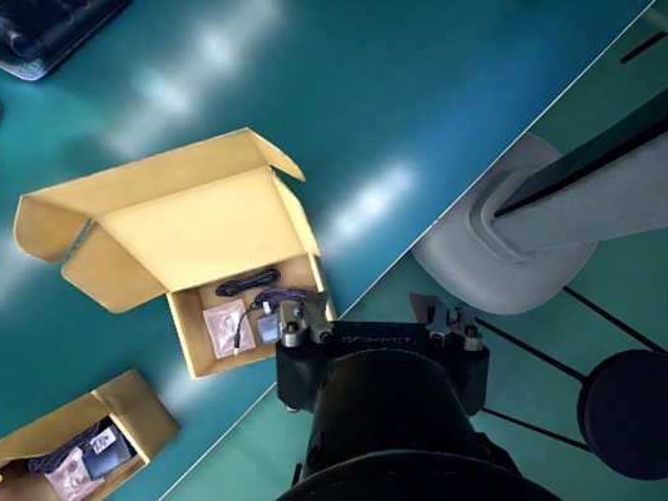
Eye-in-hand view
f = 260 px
<question>Of the stool at (641,427) and the power adapter at (270,317), which one is farther from the camera? Format: JSON</question>
<answer>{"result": "stool"}</answer>
<question>Give the depth of the black cable at (248,283) relative to the camera. Answer in cm. Format: JSON</question>
<answer>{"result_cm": 33.4}</answer>
<question>Where along the depth axis is the brown cardboard box at (161,246), counting from the camera? Answer in cm. Format: JSON</question>
<answer>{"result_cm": 26.0}</answer>
<question>How much distance separates the camera from the translucent plastic bag at (221,322)? Answer in cm. Format: JSON</question>
<answer>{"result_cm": 33.1}</answer>
<question>What's the spatial distance between the spot at (617,465) and the black cable at (248,283)? Answer in cm. Format: JSON</question>
<answer>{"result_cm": 91.5}</answer>
